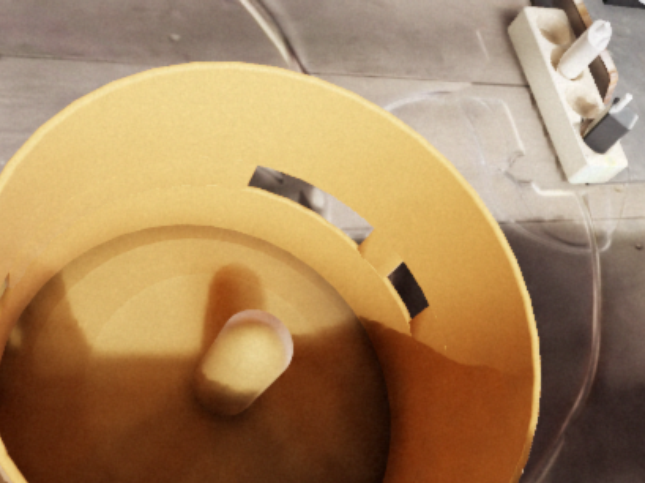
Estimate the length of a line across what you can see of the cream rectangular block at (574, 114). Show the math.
Actual size ≈ 21.1 cm
Opposite edges: (531, 6), (602, 183)
Size in the image = sqrt((602 - 531)^2 + (183 - 6)^2) = 191 px
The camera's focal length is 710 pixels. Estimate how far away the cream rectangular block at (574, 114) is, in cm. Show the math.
Depth = focal length * actual size / size in the image = 710 * 21.1 / 191 = 78.4 cm
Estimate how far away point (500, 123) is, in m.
0.76
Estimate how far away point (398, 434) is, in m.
0.35
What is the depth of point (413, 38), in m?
0.76
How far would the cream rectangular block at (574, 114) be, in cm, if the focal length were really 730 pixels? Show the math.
Depth = focal length * actual size / size in the image = 730 * 21.1 / 191 = 80.6 cm
